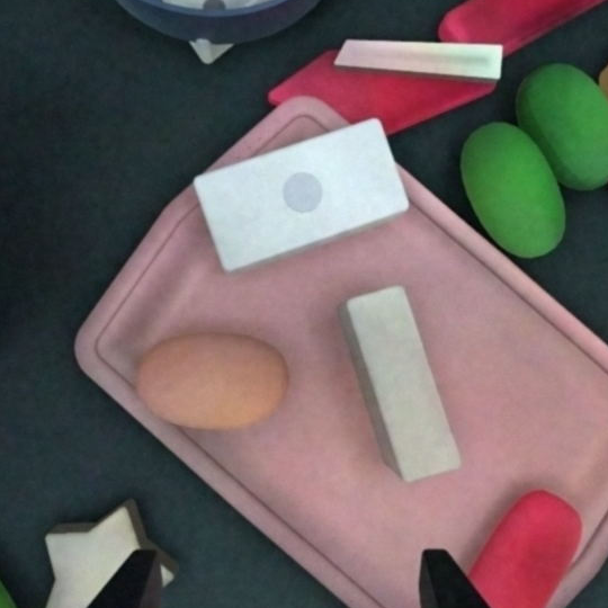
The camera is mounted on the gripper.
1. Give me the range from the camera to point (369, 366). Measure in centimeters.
Approx. 25.0 centimeters.
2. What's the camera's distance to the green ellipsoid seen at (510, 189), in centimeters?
Approx. 27.0 centimeters.
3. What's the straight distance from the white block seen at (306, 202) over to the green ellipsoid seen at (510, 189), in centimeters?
Approx. 8.2 centimeters.
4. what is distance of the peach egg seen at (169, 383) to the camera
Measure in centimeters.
Approx. 24.9 centimeters.
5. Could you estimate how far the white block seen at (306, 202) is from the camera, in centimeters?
Approx. 26.2 centimeters.
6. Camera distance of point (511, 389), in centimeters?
Approx. 28.6 centimeters.
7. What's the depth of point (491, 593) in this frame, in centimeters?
Approx. 26.1 centimeters.
